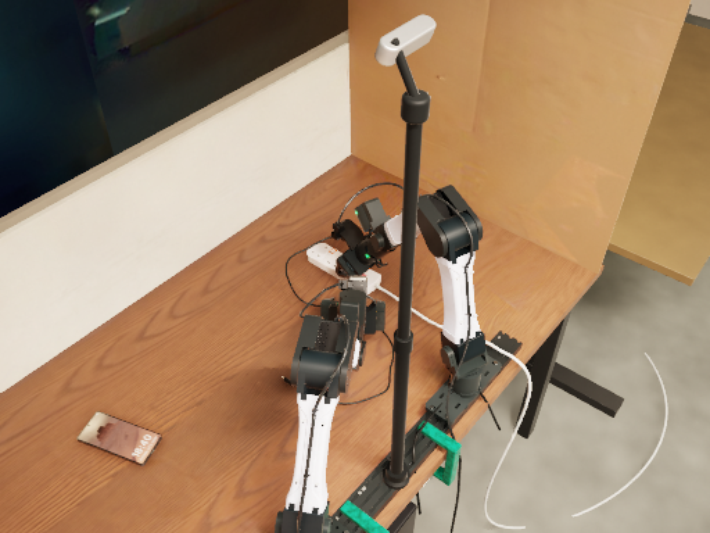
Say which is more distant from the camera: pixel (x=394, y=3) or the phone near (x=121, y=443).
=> pixel (x=394, y=3)
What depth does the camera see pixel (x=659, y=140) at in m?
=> 2.33 m
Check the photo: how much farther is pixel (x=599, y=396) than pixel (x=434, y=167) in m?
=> 0.41 m
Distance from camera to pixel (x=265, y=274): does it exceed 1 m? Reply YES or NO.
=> YES
